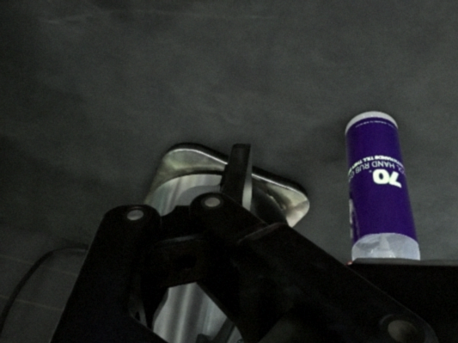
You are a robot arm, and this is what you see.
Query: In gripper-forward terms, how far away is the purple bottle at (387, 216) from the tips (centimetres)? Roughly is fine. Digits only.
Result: 10
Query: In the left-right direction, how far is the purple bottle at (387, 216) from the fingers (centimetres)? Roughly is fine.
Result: right by 4
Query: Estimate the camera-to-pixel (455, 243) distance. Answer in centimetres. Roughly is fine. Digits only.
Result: 52
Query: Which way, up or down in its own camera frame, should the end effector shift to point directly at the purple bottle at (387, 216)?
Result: down
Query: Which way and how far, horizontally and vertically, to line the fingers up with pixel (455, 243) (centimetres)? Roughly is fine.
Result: right by 18, then down by 26
